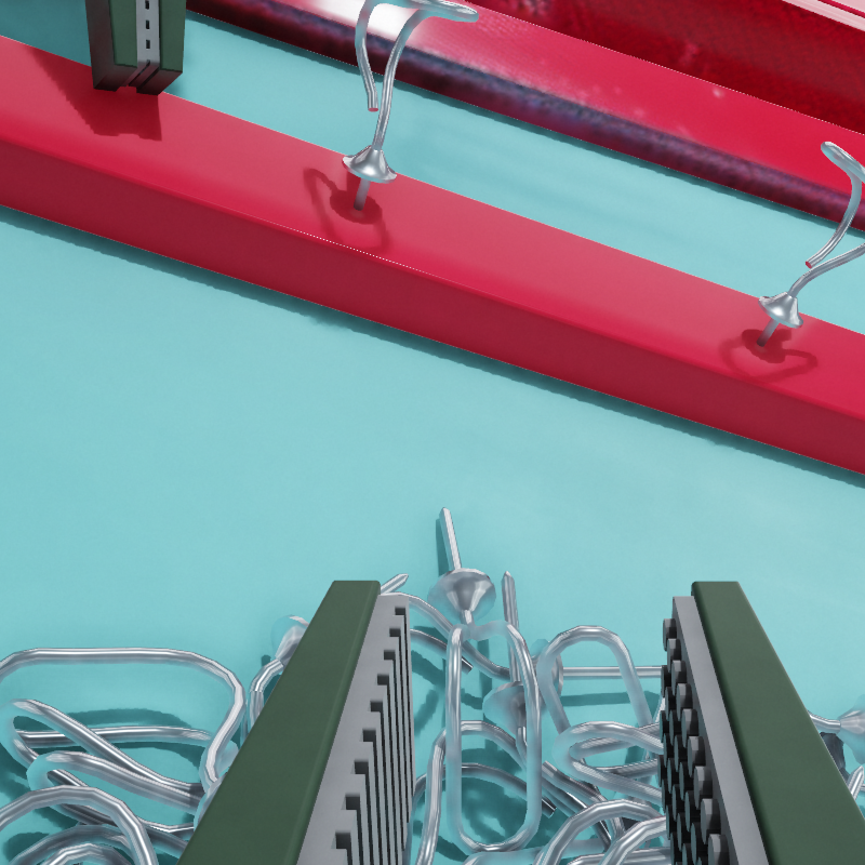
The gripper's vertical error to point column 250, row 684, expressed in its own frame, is 0.03 meters down.
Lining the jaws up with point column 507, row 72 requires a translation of 0.01 meters to the left and 0.06 meters up.
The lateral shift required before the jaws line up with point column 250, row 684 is 0.05 meters to the left.
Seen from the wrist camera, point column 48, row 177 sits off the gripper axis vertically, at 0.04 meters up.
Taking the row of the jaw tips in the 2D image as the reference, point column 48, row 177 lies above it.
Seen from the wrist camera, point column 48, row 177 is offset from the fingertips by 0.10 meters to the left.
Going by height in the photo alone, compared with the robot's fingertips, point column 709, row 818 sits lower.
